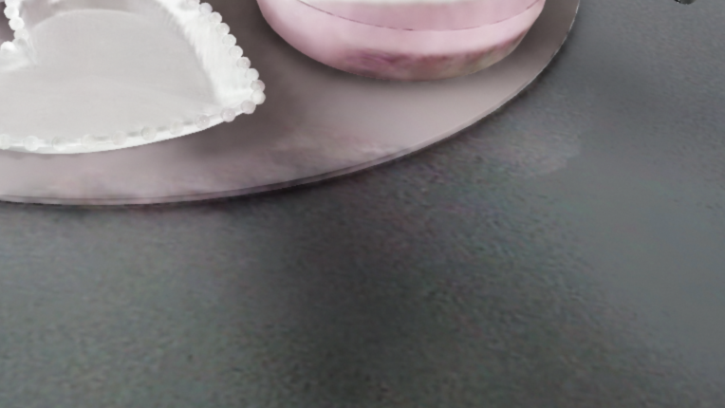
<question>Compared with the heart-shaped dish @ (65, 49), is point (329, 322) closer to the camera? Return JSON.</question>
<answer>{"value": true}</answer>
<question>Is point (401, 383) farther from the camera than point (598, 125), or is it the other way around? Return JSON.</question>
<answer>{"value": "point (598, 125)"}</answer>
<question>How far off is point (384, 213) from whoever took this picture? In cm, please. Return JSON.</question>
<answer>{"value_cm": 33}</answer>
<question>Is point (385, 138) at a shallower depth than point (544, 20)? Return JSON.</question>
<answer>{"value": true}</answer>
